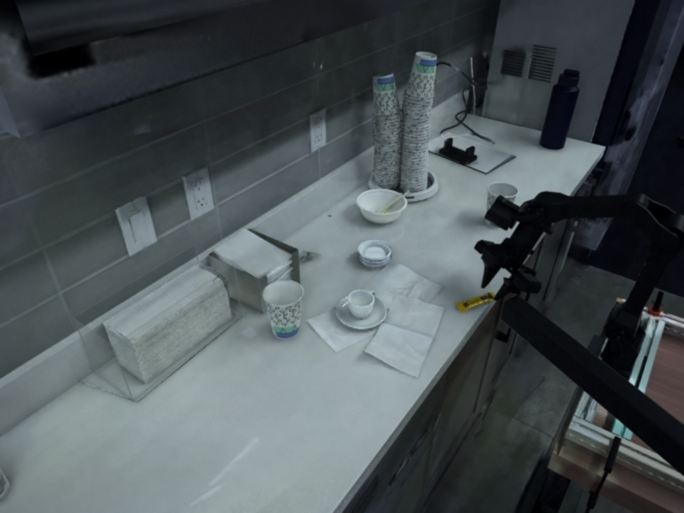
Report the depth value at the rectangular block @ <147, 361>.
1.04 meters
Depth of pixel <618, 289> from the viewer?
2.65 meters
Give me the depth of the white napkin @ <411, 351>.
1.15 meters
Need depth of the dark blue water bottle @ <557, 138> from the camera.
1.96 meters
Checking: how far is the patterned paper cup @ <280, 300> from my camera right now?
1.20 meters
Is pixel <546, 362> set back farther from the camera than the napkins @ <264, 259>? (yes/no)
yes
How much further from the camera does pixel <558, 239> appear to be than pixel <427, 473>?
0.54 meters
